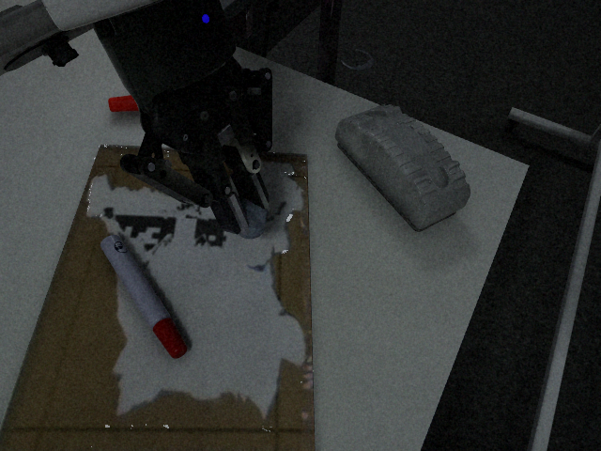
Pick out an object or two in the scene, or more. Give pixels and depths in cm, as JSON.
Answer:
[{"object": "marker", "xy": [117, 253], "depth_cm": 39.8}, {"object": "whiteboard stand", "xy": [540, 439], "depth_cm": 86.5}, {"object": "grey whiteboard eraser", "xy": [376, 150], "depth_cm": 45.9}]

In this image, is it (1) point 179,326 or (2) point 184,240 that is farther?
(2) point 184,240

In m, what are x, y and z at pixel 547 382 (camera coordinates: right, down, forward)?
(0.467, 0.298, 0.932)

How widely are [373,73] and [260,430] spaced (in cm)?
169.9

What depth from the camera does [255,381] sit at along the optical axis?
35.9 centimetres

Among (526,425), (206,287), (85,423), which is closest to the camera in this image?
(85,423)

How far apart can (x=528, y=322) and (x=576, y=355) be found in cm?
12.8

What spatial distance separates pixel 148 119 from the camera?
1.003 ft

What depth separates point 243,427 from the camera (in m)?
0.339

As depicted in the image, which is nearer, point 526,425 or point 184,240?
point 184,240

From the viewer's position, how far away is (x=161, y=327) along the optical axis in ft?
1.191

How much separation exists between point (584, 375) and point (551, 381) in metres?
0.322

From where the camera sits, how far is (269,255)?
1.402ft

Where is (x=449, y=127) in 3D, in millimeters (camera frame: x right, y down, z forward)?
(513, -339, 1696)

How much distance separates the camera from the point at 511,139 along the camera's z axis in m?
1.683

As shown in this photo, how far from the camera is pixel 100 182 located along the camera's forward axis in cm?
46.2

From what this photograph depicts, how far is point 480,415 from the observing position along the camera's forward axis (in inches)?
43.12

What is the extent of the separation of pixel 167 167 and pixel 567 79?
6.746 feet
